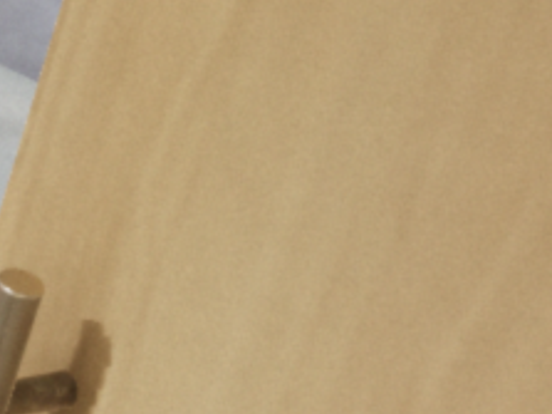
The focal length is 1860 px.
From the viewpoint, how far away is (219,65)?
1.395ft

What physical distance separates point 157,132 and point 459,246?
0.303 feet

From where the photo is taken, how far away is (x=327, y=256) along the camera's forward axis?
407 mm

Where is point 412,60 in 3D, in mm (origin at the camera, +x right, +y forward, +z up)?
(28, 386, 30)

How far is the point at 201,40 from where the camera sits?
428 mm

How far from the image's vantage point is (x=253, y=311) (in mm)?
424

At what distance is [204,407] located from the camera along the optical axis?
0.438 meters

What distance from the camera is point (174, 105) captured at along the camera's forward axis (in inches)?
17.19

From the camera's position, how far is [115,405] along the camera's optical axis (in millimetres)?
461

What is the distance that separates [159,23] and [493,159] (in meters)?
0.101

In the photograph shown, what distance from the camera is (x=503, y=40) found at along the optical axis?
0.370m

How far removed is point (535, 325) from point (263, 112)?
0.084m

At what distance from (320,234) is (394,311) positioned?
26mm

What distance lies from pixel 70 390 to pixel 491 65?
0.505 feet

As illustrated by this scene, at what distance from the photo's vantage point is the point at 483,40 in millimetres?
373

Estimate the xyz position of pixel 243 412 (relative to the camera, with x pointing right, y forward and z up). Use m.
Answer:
(-0.007, 0.429, -0.047)

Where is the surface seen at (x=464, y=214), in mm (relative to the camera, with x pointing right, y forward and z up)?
(38, 380, -2)
